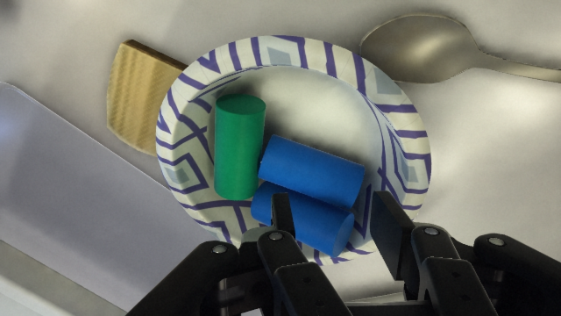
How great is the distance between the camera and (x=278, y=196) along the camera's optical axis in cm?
16.0

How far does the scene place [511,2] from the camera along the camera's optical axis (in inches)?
6.98

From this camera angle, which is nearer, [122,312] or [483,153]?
[122,312]

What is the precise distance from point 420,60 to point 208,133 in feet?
0.422

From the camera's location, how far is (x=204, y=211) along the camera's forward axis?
0.786 feet

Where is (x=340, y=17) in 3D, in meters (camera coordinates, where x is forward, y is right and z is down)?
(0.196, 0.031, -0.072)

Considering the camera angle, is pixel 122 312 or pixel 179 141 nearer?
pixel 122 312

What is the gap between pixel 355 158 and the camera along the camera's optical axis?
9.38 inches

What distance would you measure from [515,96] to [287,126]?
0.126m

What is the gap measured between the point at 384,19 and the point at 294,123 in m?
0.077

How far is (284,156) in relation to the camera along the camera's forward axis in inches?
8.60

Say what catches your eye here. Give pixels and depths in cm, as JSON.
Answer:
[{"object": "green cylinder", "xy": [235, 118], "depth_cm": 20.2}, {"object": "silver spoon", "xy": [396, 38], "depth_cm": 18.8}, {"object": "blue block", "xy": [280, 160], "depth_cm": 21.8}]

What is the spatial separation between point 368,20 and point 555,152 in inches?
5.09

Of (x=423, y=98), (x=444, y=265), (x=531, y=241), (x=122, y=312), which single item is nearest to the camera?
(x=444, y=265)

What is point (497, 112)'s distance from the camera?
0.679 ft

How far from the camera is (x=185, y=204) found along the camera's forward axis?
0.236 meters

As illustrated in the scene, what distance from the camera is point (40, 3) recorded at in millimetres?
224

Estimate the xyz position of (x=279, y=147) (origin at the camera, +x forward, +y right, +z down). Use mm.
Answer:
(221, -1, -6)
